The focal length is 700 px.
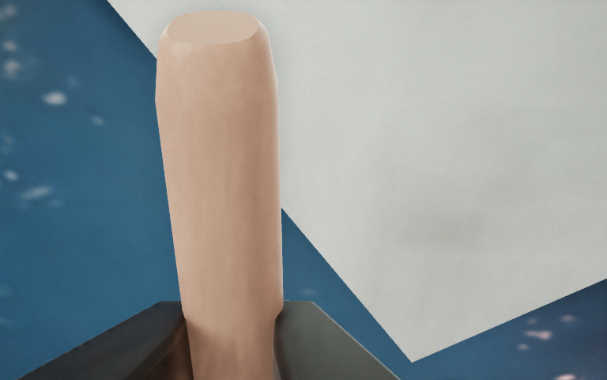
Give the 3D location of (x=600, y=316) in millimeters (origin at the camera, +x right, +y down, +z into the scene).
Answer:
(67, 29, 159)

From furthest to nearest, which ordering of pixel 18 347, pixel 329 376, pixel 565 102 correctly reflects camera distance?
1. pixel 18 347
2. pixel 565 102
3. pixel 329 376

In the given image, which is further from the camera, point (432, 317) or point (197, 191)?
point (432, 317)

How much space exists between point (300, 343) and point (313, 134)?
0.036 meters

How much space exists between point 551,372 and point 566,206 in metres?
0.087

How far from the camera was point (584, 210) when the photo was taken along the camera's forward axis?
0.097 metres

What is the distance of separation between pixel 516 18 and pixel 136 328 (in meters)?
0.057

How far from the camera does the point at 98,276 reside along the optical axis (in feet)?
0.495

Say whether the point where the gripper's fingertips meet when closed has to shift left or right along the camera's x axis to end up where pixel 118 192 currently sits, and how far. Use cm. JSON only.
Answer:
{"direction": "left", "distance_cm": 2.8}

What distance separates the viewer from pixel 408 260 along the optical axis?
103 millimetres

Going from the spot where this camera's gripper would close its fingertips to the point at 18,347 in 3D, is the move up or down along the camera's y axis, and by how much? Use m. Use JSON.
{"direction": "down", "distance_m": 0.019}

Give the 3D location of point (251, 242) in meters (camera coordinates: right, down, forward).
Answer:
(-0.005, 0.005, 0.066)

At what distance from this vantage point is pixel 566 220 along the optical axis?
0.098 m

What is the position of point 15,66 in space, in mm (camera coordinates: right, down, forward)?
(-51, -22, 123)

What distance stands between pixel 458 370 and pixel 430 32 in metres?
0.106

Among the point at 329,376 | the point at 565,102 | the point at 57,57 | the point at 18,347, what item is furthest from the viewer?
the point at 18,347

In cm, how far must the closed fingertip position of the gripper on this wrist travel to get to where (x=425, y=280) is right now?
3.5

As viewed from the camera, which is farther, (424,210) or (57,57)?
(57,57)

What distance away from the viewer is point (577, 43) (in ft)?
0.281

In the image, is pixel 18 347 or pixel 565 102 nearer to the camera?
pixel 565 102

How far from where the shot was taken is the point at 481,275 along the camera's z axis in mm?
103

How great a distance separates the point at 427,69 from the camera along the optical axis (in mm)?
88

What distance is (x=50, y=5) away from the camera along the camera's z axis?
0.117 meters

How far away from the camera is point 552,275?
103mm

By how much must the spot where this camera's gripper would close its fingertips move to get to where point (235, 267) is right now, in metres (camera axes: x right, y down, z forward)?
(0.002, -0.011, -0.016)

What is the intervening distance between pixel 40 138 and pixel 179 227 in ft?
0.252
